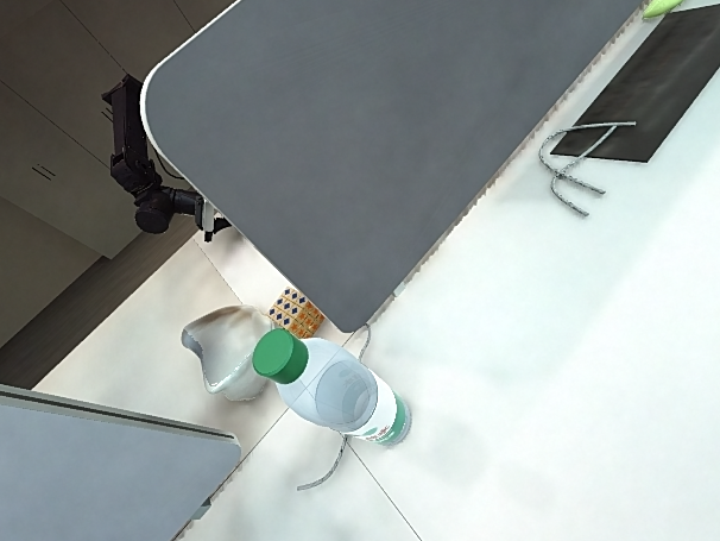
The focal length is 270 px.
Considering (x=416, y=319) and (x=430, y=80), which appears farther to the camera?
(x=416, y=319)

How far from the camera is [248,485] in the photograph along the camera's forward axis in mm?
323

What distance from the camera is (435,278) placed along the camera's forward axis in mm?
408

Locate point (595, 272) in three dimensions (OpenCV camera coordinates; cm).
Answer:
(25.9, 0.6, 34.0)

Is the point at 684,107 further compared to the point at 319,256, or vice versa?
the point at 684,107

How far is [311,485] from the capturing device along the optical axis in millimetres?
293

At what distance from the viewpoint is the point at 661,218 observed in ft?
1.157

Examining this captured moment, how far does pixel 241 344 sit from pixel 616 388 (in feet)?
1.418

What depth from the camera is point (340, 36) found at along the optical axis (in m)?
0.201

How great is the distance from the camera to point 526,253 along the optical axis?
383 mm

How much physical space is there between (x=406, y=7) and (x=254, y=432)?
1.646 feet

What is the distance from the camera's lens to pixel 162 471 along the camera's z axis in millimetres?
248

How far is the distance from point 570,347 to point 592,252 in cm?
12.6

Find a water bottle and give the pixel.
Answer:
[315, 369]

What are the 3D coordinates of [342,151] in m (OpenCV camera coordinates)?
(-0.021, -0.102, 0.240)

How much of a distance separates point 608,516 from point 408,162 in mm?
350

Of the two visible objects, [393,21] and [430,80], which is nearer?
[393,21]

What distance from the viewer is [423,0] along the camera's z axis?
23.9 centimetres
